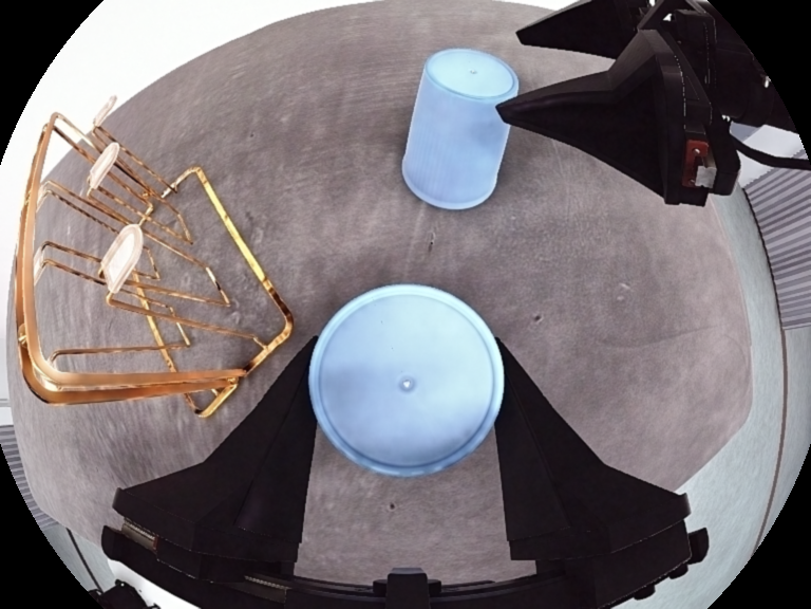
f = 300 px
1. How far does the gold wire cup rack at x=129, y=236 sit from the gripper fingertips?
(1) 6.3 centimetres (2) 3.3 centimetres (3) 11.8 centimetres
(3)
